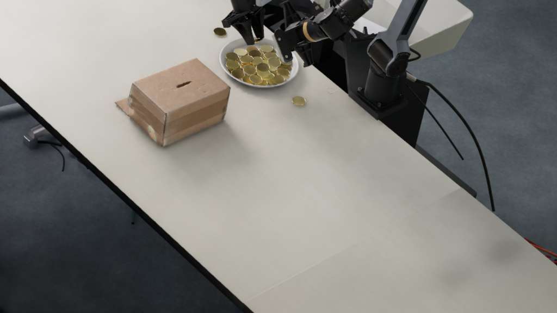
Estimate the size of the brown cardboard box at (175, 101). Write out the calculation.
Physical size ≈ 23.3 cm
Opposite edges: (133, 120), (223, 81)
Size in pixels = sqrt((223 - 133)^2 + (120 - 81)^2) = 98 px
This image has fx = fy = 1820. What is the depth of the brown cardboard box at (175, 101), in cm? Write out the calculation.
Distance = focal length * physical size / size in pixels = 1820 * 23.3 / 98 = 432.7 cm
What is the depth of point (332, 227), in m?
4.150
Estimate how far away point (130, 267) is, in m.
5.024
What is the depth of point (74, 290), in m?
4.928
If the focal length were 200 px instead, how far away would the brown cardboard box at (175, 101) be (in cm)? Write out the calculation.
Distance = focal length * physical size / size in pixels = 200 * 23.3 / 98 = 47.6 cm
